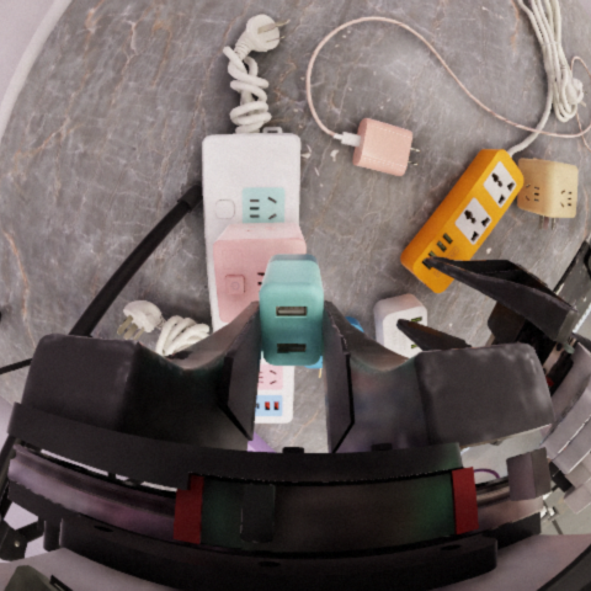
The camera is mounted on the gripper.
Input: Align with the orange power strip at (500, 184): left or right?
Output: right
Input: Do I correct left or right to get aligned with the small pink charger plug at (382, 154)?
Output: right
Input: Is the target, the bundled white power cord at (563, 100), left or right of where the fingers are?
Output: right
